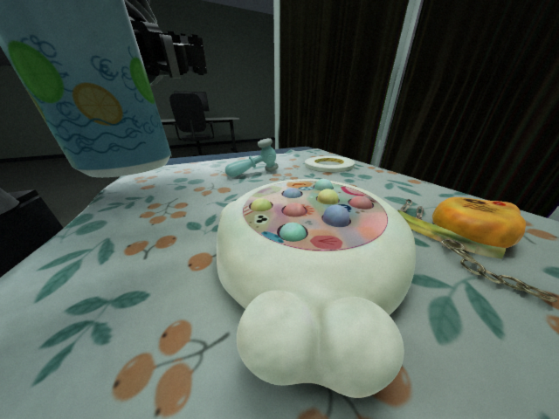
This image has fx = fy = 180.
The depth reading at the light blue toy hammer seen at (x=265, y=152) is 16.1 in.
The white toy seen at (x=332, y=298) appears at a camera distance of 3.9 in.
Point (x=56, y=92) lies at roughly 3.4 in from the camera.
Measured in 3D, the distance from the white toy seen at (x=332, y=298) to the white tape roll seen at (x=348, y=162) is 16.8 in.
